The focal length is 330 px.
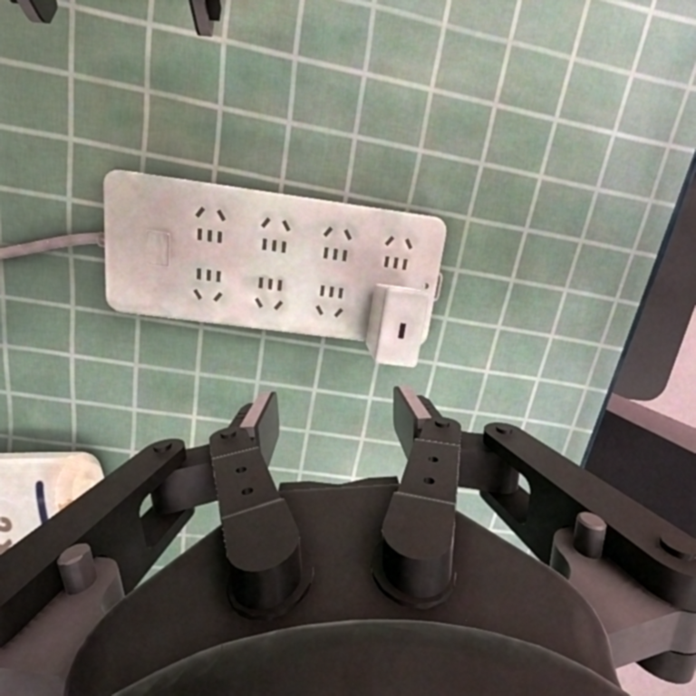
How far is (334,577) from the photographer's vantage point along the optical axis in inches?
2.32

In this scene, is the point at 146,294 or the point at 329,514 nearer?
the point at 329,514

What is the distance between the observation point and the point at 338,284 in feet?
0.76

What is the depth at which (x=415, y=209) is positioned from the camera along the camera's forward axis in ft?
0.82

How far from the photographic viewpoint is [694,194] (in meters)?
0.77

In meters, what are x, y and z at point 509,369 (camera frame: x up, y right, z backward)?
(-0.018, 0.138, -0.283)

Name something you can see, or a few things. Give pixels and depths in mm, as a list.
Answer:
- white power strip [185,265]: 222 mm
- white charger [402,340]: 190 mm
- power strip cable [91,236]: 227 mm

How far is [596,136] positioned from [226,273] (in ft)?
0.94

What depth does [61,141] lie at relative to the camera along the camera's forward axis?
0.745 feet

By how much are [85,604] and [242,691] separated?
0.06 m

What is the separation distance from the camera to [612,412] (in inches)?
18.05

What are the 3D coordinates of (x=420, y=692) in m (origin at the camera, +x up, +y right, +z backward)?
(-0.023, 0.005, -0.022)

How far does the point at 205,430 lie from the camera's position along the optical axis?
27.9 centimetres

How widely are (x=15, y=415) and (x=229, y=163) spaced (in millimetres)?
262

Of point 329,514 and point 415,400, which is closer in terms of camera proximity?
point 329,514

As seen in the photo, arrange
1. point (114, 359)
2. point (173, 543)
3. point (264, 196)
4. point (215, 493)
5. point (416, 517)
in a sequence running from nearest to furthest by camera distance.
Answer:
point (416, 517)
point (215, 493)
point (264, 196)
point (114, 359)
point (173, 543)

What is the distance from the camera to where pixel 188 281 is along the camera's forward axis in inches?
8.82

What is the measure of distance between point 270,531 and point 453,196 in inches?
10.16
